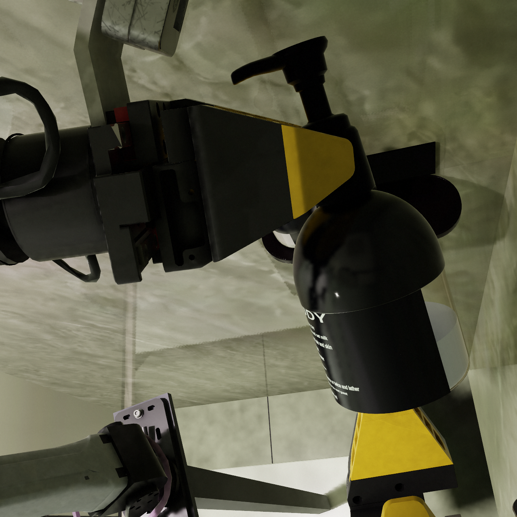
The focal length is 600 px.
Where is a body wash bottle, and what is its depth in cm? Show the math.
Location: (398, 272)
Opposite edges: (309, 325), (448, 281)
Size in the image = sqrt((448 - 309)^2 + (325 - 281)^2) = 146 px
Real size: about 6.3 cm
Depth = focal length * real size / size in the image = 600 * 6.3 / 146 = 25.9 cm
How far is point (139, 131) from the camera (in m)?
0.23
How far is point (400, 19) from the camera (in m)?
0.56
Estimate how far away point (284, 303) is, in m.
1.22
